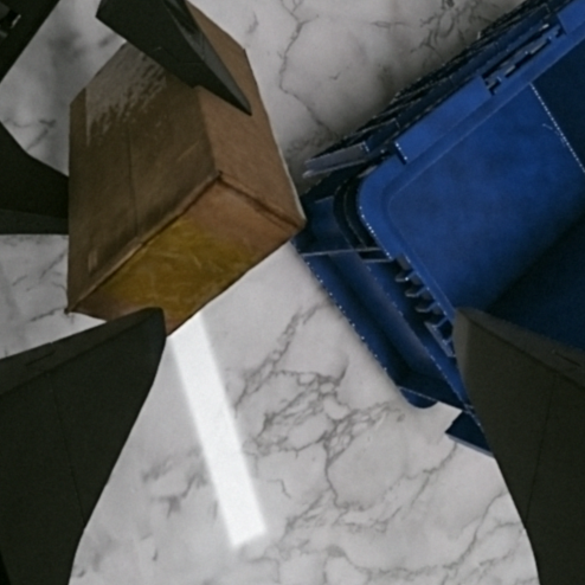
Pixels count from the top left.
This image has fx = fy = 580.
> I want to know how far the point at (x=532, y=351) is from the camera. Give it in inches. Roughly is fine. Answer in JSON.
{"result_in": 4}
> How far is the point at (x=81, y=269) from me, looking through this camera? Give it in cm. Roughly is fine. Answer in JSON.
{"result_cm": 22}
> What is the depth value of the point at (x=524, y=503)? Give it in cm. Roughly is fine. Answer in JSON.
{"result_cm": 12}
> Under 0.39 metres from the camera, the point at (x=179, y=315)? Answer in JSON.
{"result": true}
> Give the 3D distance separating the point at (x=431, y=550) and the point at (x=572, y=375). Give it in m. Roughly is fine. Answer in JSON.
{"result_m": 0.44}
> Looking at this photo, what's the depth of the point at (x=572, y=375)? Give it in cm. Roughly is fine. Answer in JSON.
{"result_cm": 10}
